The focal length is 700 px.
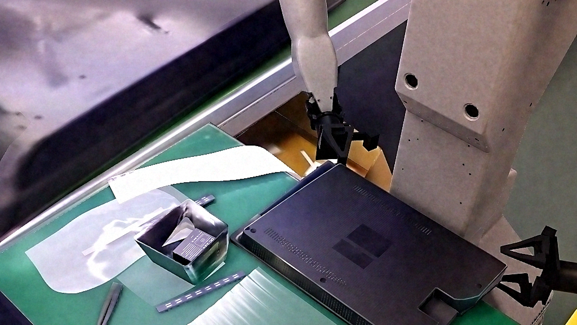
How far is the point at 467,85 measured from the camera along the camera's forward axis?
44.58 inches

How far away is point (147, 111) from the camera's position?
1.496 m

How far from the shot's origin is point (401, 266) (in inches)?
49.47

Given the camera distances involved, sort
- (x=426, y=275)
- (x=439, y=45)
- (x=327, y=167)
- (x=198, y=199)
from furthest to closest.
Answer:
(x=327, y=167), (x=198, y=199), (x=426, y=275), (x=439, y=45)

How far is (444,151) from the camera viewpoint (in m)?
1.315

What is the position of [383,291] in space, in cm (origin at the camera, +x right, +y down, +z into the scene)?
(16.4, 22.3, 120.8)

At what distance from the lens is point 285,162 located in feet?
6.763

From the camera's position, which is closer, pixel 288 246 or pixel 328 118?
pixel 288 246

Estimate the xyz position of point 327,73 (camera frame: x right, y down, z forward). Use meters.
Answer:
(0.088, -0.201, 1.578)

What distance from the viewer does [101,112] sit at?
1388mm

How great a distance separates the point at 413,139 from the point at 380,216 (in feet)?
0.534

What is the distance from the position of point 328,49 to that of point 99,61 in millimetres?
500

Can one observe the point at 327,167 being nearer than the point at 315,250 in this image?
No

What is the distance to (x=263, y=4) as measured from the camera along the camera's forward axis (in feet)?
5.682

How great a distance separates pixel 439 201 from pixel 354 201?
169 mm

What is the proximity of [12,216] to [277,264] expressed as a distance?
49.4 centimetres

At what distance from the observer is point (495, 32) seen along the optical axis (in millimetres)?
1052
